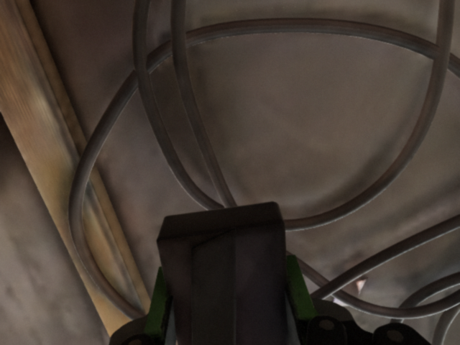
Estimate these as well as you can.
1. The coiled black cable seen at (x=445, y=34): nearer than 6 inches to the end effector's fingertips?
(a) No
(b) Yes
(a)
